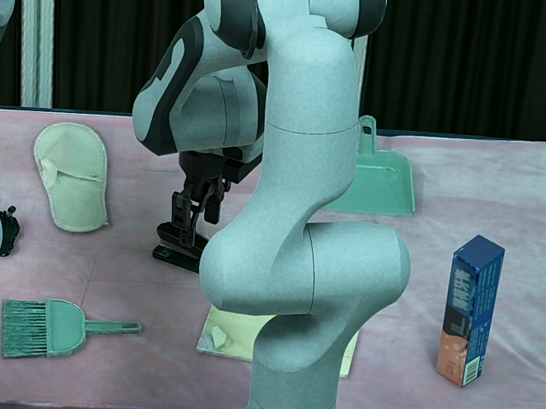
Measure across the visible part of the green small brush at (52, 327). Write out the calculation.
Physical size ≈ 19.4 cm
Edge pixels: (2, 327), (141, 327)
Size in pixels = 141 − 2 = 139 px
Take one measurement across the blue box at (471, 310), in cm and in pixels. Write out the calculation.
Physical size ≈ 6.6 cm
Edge pixels: (445, 306), (492, 315)
Size in pixels = √((492 − 445)² + (315 − 306)²) = 48 px
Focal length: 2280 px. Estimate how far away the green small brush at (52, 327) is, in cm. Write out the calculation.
Depth = focal length × physical size / size in pixels = 2280 × 19.4 / 139 = 318.2 cm
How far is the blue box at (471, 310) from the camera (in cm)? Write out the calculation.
Depth = focal length × physical size / size in pixels = 2280 × 6.6 / 48 = 313.5 cm
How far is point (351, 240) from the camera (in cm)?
273.3
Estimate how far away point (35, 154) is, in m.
3.553
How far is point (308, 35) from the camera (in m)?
2.643
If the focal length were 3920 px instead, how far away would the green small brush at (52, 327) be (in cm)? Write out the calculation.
Depth = focal length × physical size / size in pixels = 3920 × 19.4 / 139 = 547.1 cm
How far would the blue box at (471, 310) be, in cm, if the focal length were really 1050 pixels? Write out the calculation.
Depth = focal length × physical size / size in pixels = 1050 × 6.6 / 48 = 144.4 cm
